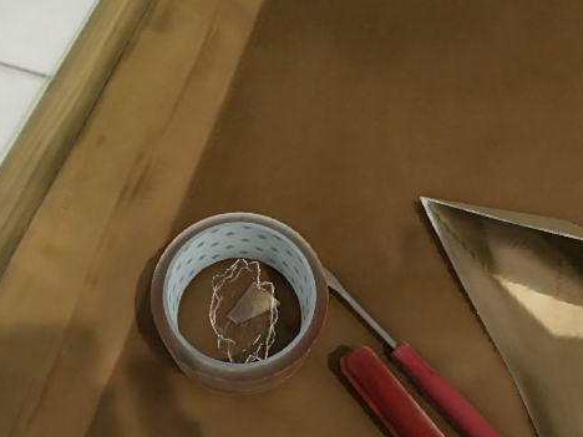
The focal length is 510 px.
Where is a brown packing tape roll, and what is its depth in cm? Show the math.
Location: (212, 244)
Edges: (176, 237), (302, 363)
Apparent size = √((302 - 176)² + (363 - 237)²) = 178 px
Actual size ≈ 10.2 cm
Distance = focal length · actual size / apparent size = 510 · 10.2 / 178 = 29.2 cm
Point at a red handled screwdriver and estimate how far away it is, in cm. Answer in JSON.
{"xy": [445, 401], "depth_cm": 30.1}
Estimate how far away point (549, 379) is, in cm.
31.6
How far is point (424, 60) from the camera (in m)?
0.427
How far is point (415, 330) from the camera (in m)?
0.332
